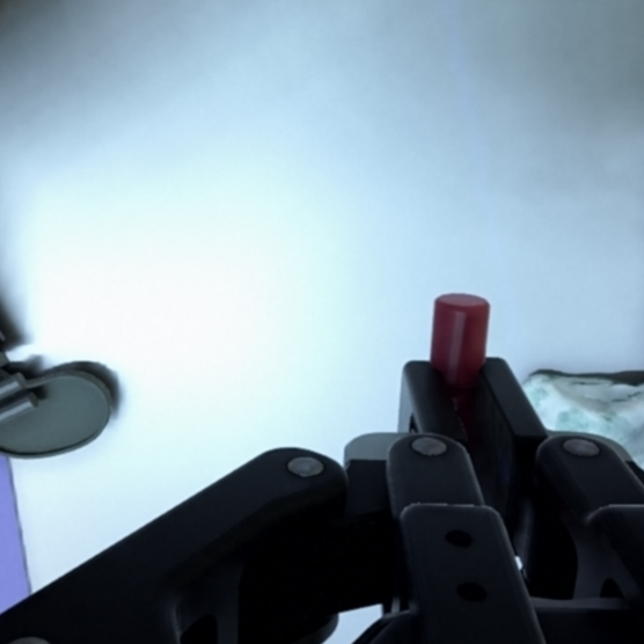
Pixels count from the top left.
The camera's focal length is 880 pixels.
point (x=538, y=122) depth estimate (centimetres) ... 32
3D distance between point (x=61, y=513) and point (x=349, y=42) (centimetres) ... 22
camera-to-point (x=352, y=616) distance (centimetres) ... 38
